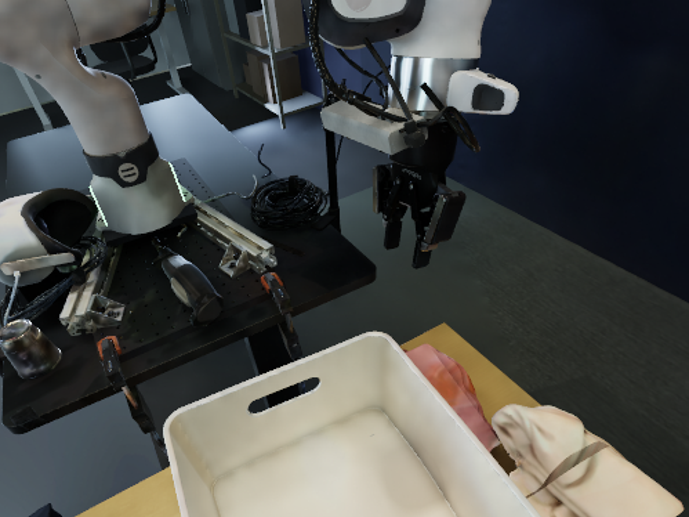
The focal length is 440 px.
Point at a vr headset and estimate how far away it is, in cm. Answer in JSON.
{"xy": [51, 227], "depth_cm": 78.7}
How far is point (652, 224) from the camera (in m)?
1.76
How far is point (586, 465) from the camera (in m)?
0.47
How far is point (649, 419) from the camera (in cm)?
145.1
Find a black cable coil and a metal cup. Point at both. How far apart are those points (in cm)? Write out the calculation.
Black cable coil: at (261, 208), depth ~ 88.4 cm
Metal cup: at (29, 350), depth ~ 62.2 cm
Gap across the image ~ 40.4 cm
Depth gap = 88.4 - 62.2 = 26.2 cm
Total distance = sqrt(gap across the image**2 + depth gap**2) = sqrt(40.4**2 + 26.2**2) = 48.2 cm
